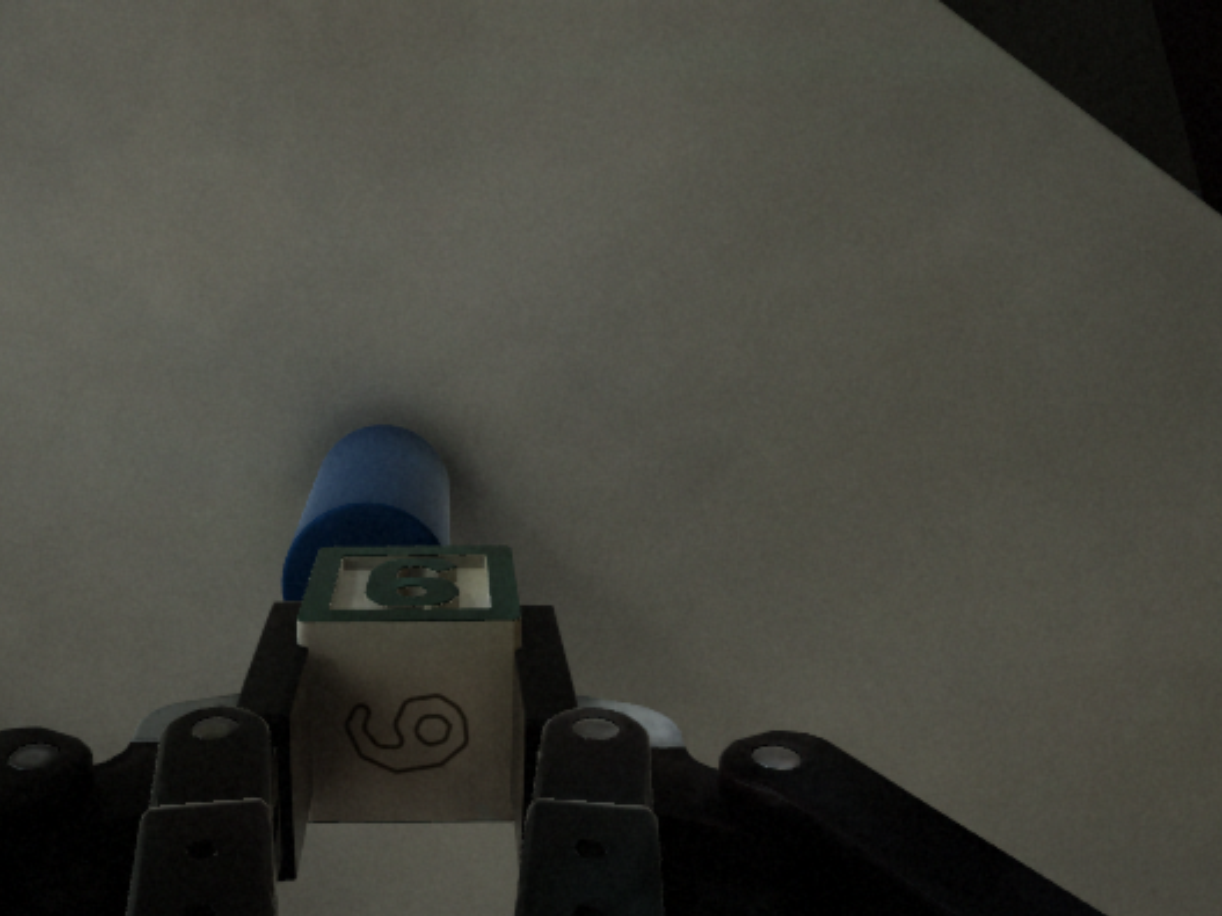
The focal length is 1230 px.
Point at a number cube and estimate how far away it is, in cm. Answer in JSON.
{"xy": [409, 613], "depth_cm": 16.3}
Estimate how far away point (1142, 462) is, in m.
0.264
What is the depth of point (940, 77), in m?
0.241
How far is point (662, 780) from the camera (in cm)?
13.6
